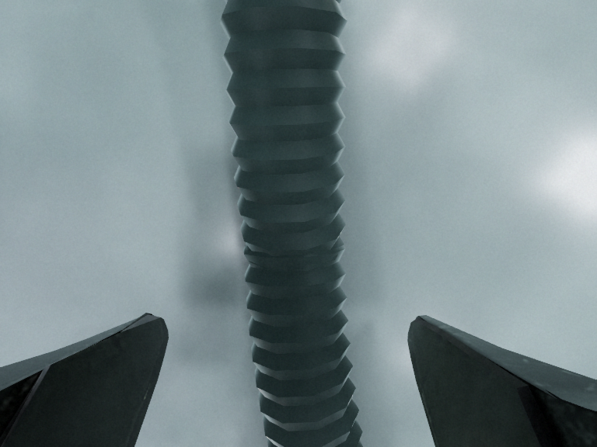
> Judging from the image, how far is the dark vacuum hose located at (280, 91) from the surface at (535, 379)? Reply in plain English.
Measured point to point, the dark vacuum hose located at (280, 91) and the surface at (535, 379) are 8.3 cm apart.
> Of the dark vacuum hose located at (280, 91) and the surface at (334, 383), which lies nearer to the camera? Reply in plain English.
Out of the dark vacuum hose located at (280, 91) and the surface at (334, 383), closest to the camera is the dark vacuum hose located at (280, 91).
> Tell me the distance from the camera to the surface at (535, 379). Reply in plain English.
Seen from the camera, the surface at (535, 379) lies at a depth of 6.3 cm.
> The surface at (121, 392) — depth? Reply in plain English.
The depth at the surface at (121, 392) is 9.4 cm.
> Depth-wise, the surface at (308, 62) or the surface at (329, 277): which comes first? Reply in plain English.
Depth-wise, of the surface at (308, 62) and the surface at (329, 277), the nearer is the surface at (308, 62).
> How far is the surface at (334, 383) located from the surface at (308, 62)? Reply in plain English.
The segment joining the surface at (334, 383) and the surface at (308, 62) has a length of 10.0 cm.
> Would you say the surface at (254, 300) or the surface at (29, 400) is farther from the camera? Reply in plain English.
Comparing the surface at (29, 400) and the surface at (254, 300), the more distant object is the surface at (254, 300).
